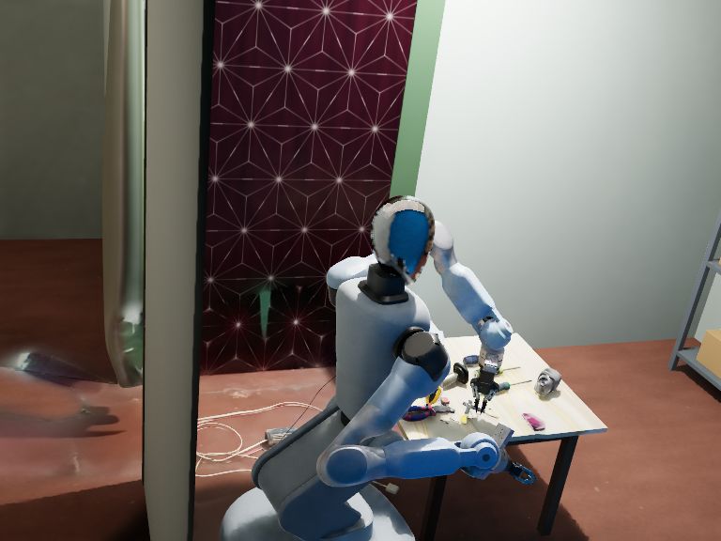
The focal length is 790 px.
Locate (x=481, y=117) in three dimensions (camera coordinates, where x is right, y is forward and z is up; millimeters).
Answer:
(519, 3397, 656)

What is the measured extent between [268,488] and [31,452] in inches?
46.59

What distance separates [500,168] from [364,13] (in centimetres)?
96.4

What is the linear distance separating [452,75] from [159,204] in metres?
1.690

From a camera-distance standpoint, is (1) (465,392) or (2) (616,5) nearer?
(1) (465,392)

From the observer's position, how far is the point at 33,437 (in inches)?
117.40

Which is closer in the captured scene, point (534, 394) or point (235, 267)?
point (534, 394)

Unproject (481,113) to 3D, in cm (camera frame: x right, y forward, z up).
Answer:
(51.8, 338.7, 67.5)

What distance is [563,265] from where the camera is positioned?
390.0 centimetres

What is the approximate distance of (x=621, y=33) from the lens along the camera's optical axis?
11.260 ft

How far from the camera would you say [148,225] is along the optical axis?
7.548 ft

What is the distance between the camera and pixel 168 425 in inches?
75.43

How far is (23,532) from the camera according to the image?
2557 mm

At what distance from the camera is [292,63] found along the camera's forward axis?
9.864 feet

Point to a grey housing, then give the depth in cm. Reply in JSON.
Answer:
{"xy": [551, 381], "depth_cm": 272.8}

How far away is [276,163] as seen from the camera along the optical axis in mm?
3163

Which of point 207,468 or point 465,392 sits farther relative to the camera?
point 207,468

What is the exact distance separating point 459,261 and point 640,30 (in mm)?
1287
